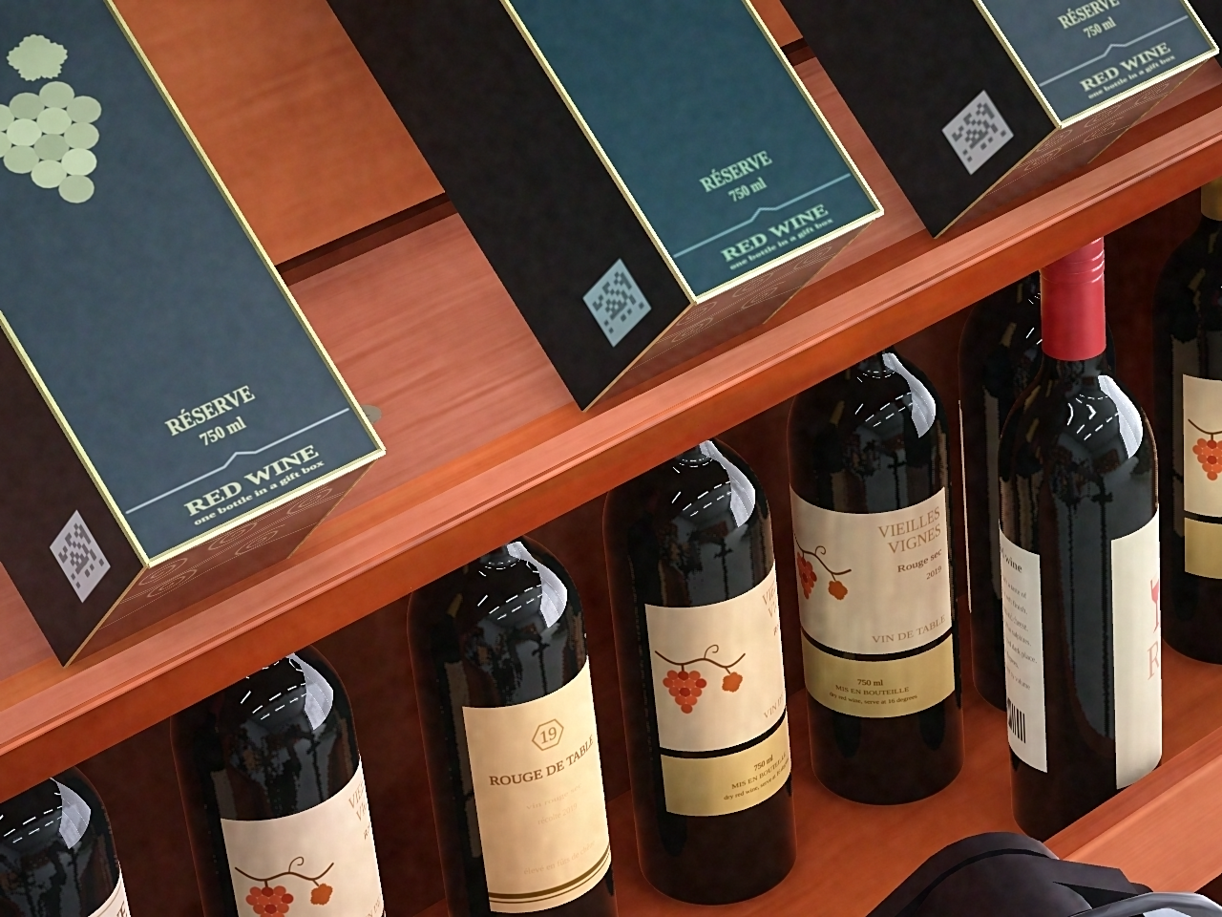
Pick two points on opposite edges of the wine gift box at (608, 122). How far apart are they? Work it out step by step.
Physical size ~ 13.4 cm
Endpoints: (460, 215), (765, 24)
Size in pixels = sqrt((765 - 460)**2 + (215 - 24)**2) = 360 px
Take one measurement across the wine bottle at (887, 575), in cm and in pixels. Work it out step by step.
Physical size ~ 7.3 cm
Endpoints: (797, 581), (955, 571)
Size in pixels = sqrt((955 - 797)**2 + (581 - 571)**2) = 158 px
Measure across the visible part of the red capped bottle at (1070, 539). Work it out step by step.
Physical size ~ 7.0 cm
Endpoints: (999, 542), (1158, 537)
Size in pixels = sqrt((1158 - 999)**2 + (542 - 537)**2) = 159 px
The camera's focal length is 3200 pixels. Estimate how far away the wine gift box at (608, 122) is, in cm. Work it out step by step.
Distance from the camera = focal length * physical size / size in pixels = 3200 * 13.4 / 360 = 119.1 cm
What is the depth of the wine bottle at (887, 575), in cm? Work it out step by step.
Distance from the camera = focal length * physical size / size in pixels = 3200 * 7.3 / 158 = 147.8 cm
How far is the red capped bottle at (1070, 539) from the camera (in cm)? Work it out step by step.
Distance from the camera = focal length * physical size / size in pixels = 3200 * 7.0 / 159 = 140.9 cm
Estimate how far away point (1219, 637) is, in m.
1.586
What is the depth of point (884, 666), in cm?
147.7
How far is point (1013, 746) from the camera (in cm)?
146.8
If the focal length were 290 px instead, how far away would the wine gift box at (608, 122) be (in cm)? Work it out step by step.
Distance from the camera = focal length * physical size / size in pixels = 290 * 13.4 / 360 = 10.8 cm
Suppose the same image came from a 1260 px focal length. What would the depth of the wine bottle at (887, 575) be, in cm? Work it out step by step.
Distance from the camera = focal length * physical size / size in pixels = 1260 * 7.3 / 158 = 58.2 cm
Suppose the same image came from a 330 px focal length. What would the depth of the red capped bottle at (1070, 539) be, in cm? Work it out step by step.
Distance from the camera = focal length * physical size / size in pixels = 330 * 7.0 / 159 = 14.5 cm
